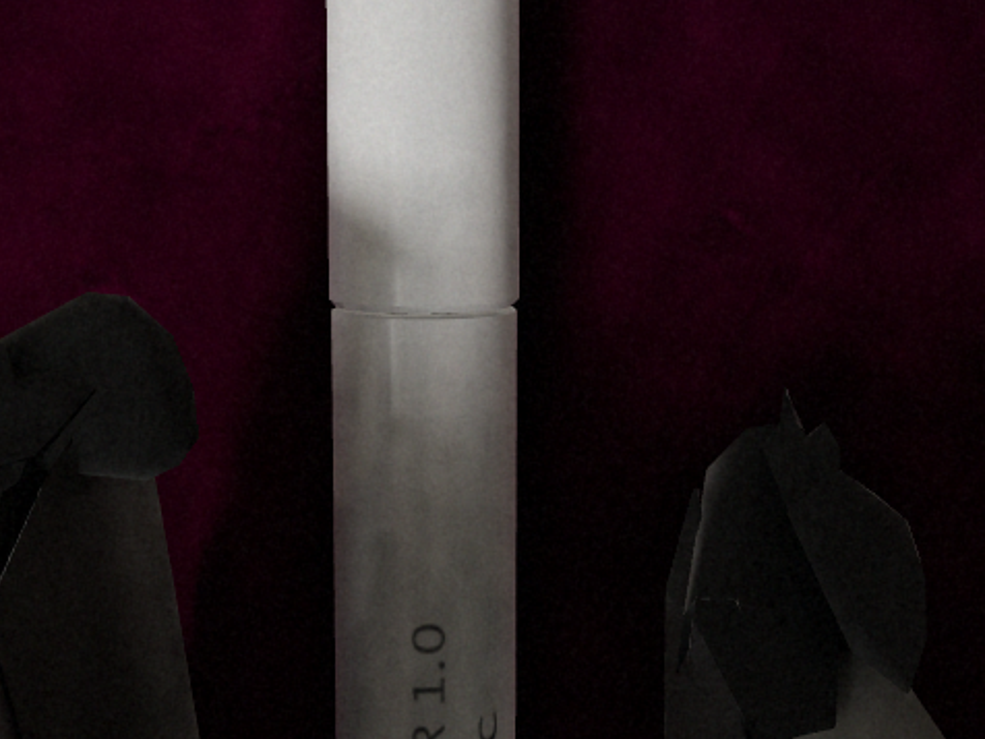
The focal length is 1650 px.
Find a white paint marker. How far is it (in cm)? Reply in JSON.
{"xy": [456, 692], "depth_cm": 13.2}
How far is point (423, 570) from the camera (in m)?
0.130
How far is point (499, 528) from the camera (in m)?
0.133
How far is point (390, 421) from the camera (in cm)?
12.9
